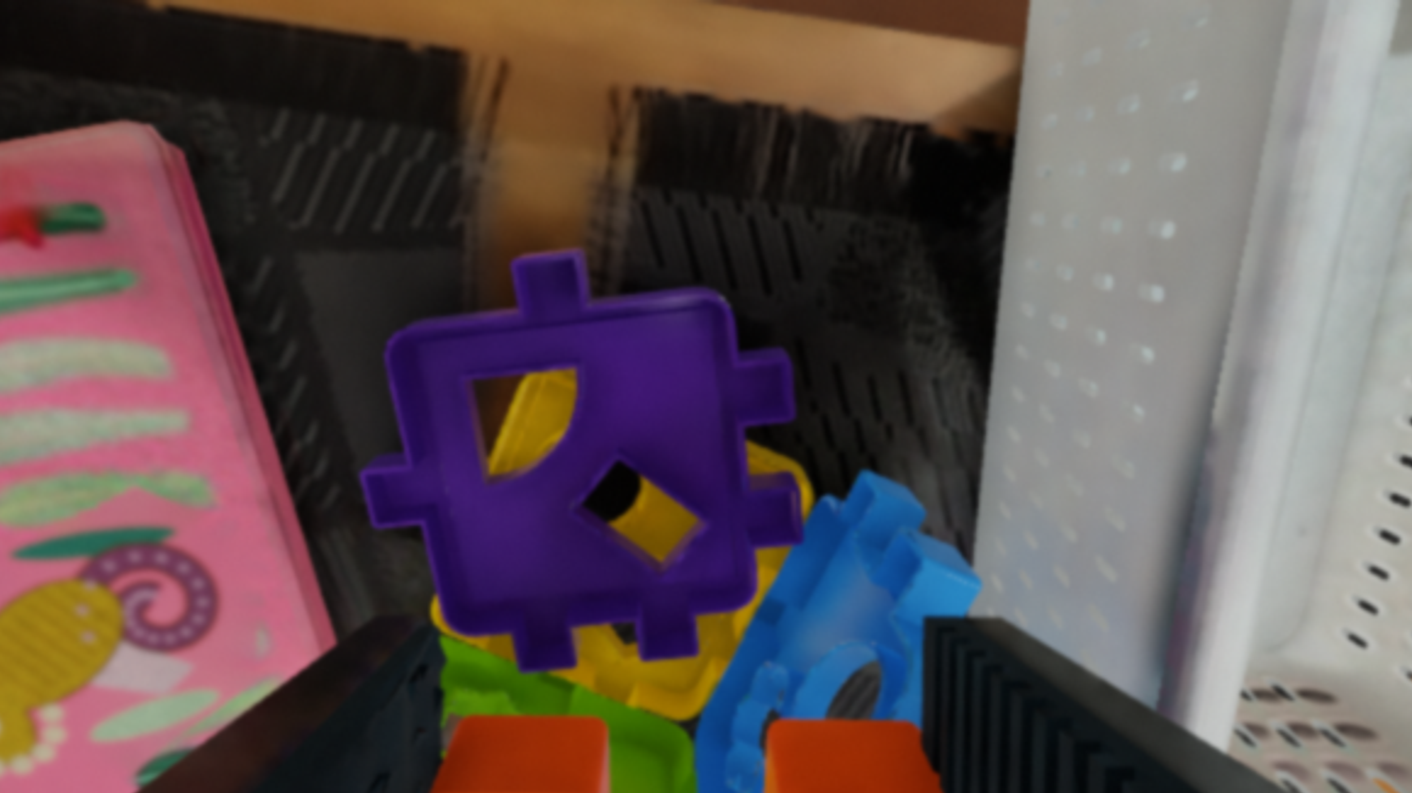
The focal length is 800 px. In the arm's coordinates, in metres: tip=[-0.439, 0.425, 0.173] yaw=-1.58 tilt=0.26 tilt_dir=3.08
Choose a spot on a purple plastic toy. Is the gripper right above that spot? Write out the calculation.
Purple plastic toy: pixel (480, 543)
Going straight down, the gripper lands at: (674, 395)
Offset right in the image ≈ -0.058 m
Offset up in the image ≈ -0.047 m
Image right, in the arm's axes = (cos(yaw), sin(yaw)) = (cos(-1.58), sin(-1.58)) = (-0.009, -1.000)
Image up, in the arm's axes = (-sin(yaw), cos(yaw)) = (1.000, -0.009)
Move = offset right × image right + offset up × image up = -0.058 × (-0.009, -1.000) + (-0.047) × (1.000, -0.009) = (-0.046, 0.058) m
New position = tip + move = (-0.439, 0.425) + (-0.046, 0.058) = (-0.485, 0.483) m
Distance to move = √((-0.046)² + 0.058²) = 0.074 m
Lined up (within 0.02 m)? 0.074 ≥ 0.02, so no
